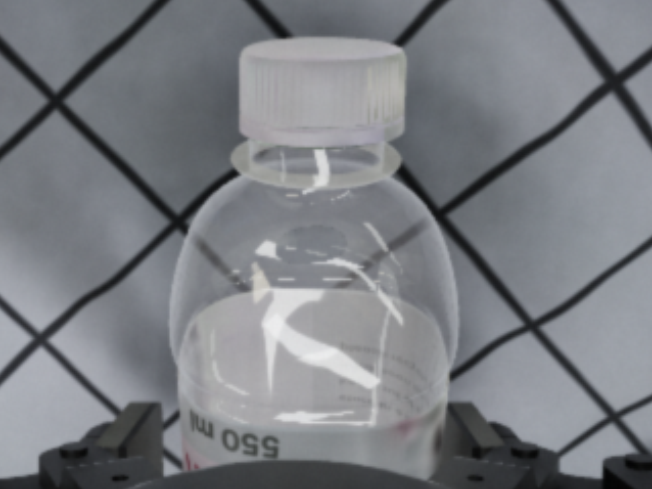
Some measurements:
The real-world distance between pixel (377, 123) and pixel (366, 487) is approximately 4 inches.
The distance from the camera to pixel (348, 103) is 6 inches.
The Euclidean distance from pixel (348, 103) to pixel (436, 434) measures 3 inches.
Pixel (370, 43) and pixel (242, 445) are 3 inches apart.
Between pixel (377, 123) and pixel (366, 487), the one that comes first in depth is pixel (366, 487).
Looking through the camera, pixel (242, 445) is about 6 inches away.
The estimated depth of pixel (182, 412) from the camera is 7 inches.
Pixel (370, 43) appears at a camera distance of 6 inches.
